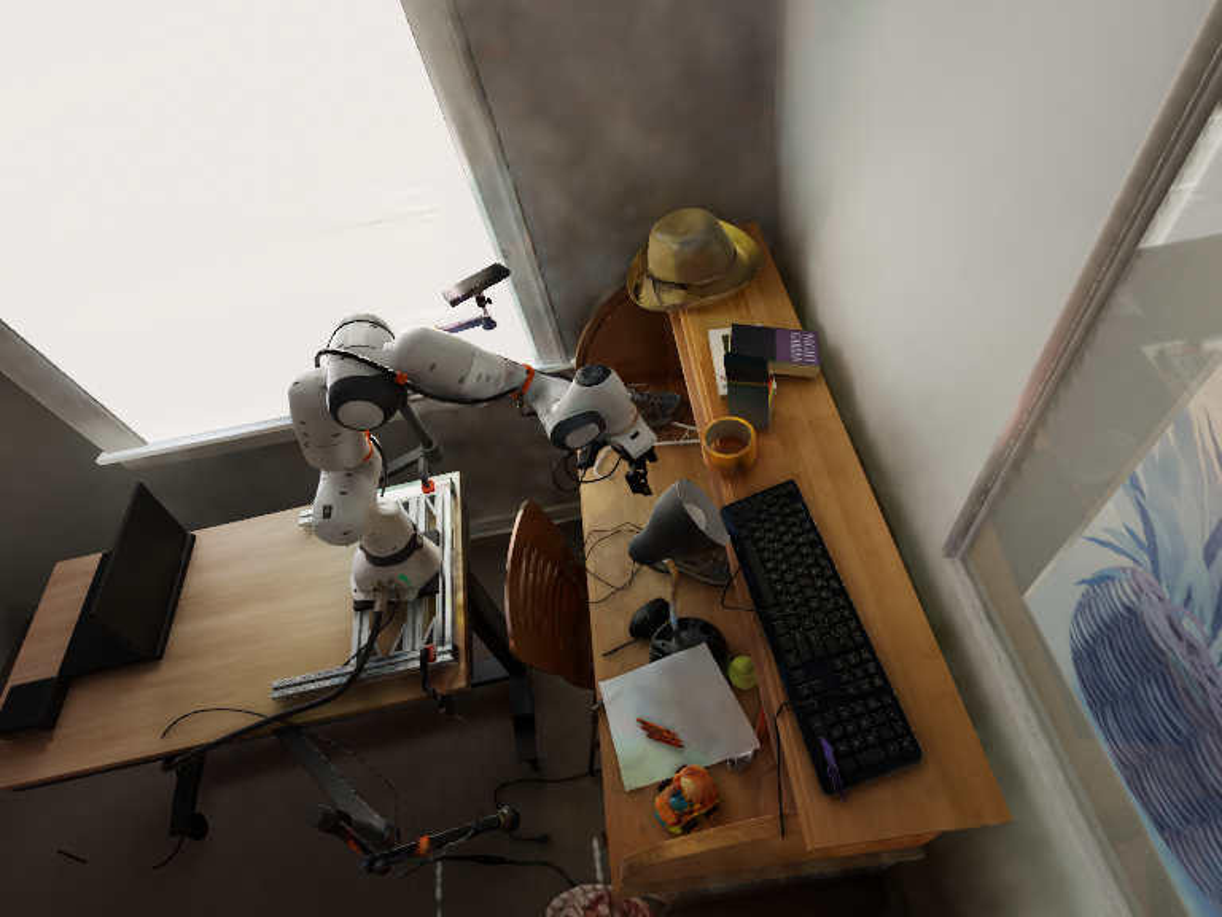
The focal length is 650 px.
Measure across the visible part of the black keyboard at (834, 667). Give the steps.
Real size ≈ 43.6 cm
Edge pixels: (768, 489), (875, 779)
Apparent size = √((875 - 768)² + (779 - 489)²) = 309 px
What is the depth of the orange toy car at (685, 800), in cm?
115.7
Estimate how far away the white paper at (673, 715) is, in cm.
133.0
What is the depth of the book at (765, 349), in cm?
120.1
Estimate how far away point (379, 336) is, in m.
1.081
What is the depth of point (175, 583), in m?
1.689
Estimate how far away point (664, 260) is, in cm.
140.0
